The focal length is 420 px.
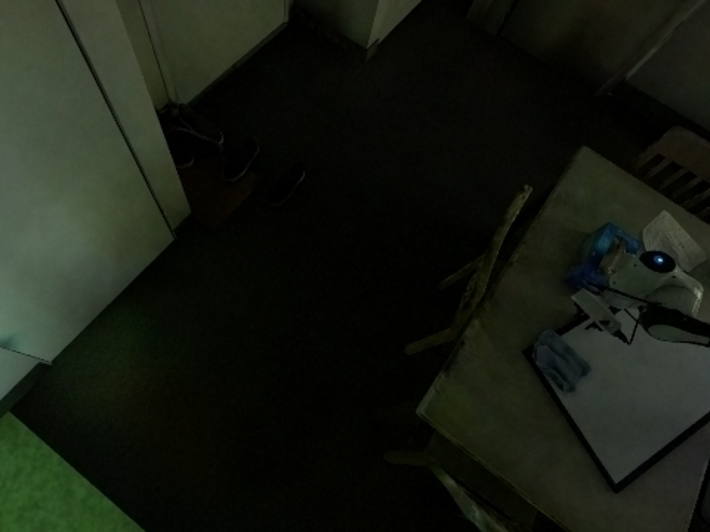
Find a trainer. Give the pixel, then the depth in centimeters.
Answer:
(278, 195), 214.2 centimeters

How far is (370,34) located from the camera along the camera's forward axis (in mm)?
2478

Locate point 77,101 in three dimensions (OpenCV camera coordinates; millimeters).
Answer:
(-731, -434, 1056)

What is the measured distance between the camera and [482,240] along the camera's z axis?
2.35 m

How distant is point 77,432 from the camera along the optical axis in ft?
5.38

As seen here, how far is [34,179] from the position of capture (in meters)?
1.08

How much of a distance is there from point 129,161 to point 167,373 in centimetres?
92.4

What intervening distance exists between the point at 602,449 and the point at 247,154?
1904 mm

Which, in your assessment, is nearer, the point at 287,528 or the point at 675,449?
the point at 675,449

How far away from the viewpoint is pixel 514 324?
1.35 metres

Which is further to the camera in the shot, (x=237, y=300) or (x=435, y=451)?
(x=237, y=300)

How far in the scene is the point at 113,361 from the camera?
5.778ft

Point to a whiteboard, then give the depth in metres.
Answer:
(639, 427), 1.290 metres

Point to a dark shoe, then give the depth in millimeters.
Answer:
(209, 130), 2200 millimeters

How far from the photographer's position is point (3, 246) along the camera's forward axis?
1.12 meters

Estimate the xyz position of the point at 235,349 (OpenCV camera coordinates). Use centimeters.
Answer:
(-54.6, 38.0, 188.2)

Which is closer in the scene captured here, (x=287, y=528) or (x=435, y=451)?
(x=435, y=451)

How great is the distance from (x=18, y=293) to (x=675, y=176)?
2.38 metres

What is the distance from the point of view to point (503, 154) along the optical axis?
2.60m

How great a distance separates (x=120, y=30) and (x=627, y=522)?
1.87 m

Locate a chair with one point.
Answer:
(484, 266)
